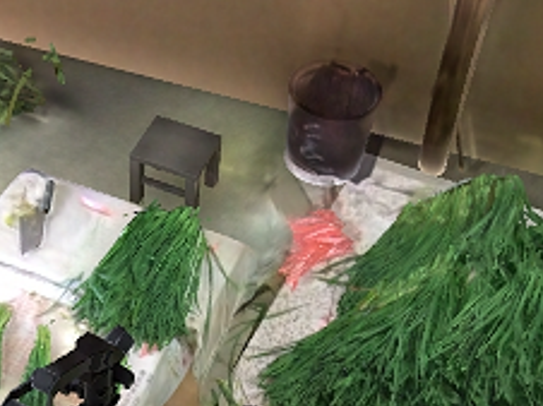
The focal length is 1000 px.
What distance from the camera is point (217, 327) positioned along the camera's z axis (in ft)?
8.17

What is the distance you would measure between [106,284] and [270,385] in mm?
535

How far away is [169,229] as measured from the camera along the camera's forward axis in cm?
251.2

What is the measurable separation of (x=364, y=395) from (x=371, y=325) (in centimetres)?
20.2

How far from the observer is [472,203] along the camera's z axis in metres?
2.87

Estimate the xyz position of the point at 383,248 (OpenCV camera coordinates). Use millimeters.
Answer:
(315, 132, 2894)

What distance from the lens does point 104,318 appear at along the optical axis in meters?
2.33

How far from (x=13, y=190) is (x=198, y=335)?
26.41 inches

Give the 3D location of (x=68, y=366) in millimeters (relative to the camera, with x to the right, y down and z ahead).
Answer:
(-372, 299, 1803)

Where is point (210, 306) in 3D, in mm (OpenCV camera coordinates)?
(-148, 250, 2422)

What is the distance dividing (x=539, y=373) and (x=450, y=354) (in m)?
0.20

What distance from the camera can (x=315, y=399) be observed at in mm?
2525

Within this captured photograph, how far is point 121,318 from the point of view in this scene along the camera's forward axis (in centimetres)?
234.5

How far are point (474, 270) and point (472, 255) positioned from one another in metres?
0.04

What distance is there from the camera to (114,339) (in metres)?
1.99

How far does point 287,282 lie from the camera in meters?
2.86

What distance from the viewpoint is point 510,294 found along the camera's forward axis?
8.204ft
